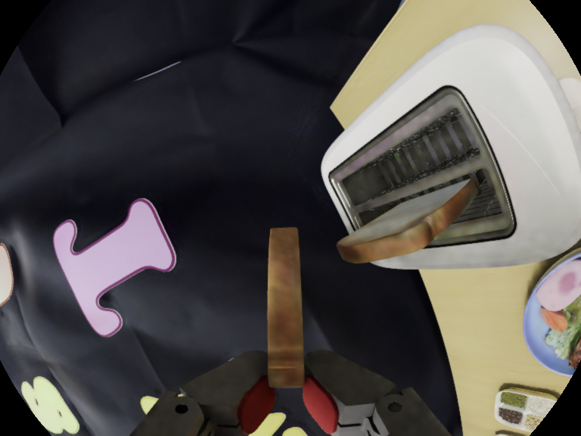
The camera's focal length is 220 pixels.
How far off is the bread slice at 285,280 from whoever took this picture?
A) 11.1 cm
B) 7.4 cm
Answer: A
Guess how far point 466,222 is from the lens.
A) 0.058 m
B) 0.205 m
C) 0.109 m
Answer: C
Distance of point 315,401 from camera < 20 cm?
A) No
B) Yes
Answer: B
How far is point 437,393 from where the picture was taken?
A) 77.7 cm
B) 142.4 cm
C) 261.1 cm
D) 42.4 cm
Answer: D
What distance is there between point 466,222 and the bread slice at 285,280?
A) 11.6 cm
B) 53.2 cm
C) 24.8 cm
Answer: A
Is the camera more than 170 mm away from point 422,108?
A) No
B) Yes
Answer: A
